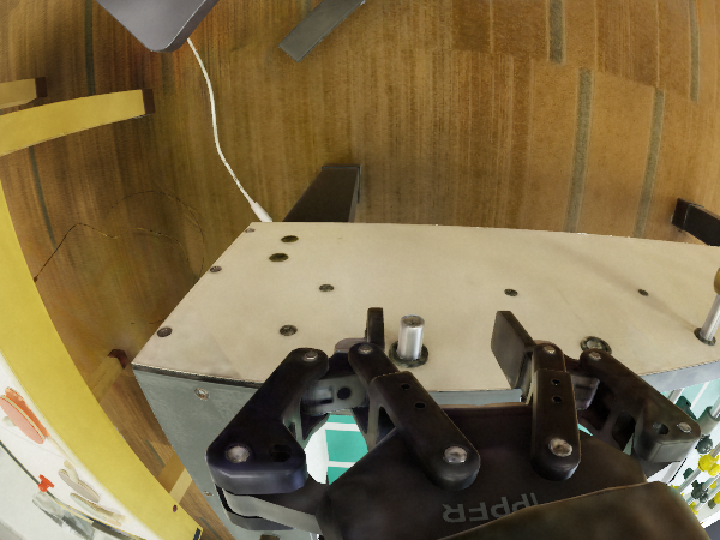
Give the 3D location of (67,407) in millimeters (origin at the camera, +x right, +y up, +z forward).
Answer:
(-625, -297, 534)

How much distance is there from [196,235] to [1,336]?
0.76 metres

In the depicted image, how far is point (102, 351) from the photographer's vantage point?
142.2 centimetres

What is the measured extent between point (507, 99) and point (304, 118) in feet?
1.90

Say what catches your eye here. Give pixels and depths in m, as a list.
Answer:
- foosball rod (411, 325): 0.216 m

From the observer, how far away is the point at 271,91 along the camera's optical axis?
88.6cm

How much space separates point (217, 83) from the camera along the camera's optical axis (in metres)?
0.87

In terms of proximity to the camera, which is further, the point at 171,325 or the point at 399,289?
the point at 399,289

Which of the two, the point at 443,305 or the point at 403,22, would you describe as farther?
the point at 403,22

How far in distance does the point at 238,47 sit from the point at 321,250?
811 mm

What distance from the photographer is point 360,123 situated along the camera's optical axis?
0.92 metres

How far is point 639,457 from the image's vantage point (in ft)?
0.23

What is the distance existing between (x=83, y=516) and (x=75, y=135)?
4.877 feet

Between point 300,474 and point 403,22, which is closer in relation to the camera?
point 300,474

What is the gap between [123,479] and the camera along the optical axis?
65.4cm

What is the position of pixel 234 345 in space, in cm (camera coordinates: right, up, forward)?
(-8.9, -5.4, 23.8)

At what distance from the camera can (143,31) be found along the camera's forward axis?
0.21 metres

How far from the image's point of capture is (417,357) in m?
0.22
